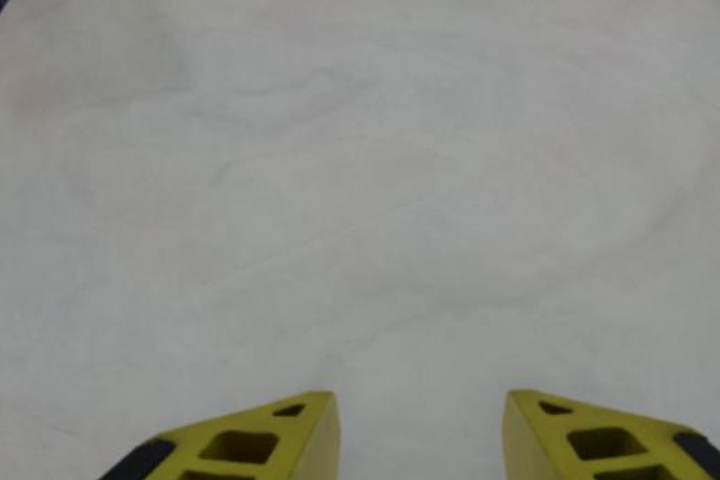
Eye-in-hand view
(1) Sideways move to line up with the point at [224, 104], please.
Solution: left 95 millimetres
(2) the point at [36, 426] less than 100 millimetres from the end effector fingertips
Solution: nope
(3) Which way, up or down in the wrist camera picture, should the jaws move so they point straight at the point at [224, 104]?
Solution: up
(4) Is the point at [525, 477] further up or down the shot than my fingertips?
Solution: down
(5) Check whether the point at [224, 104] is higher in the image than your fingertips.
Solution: yep
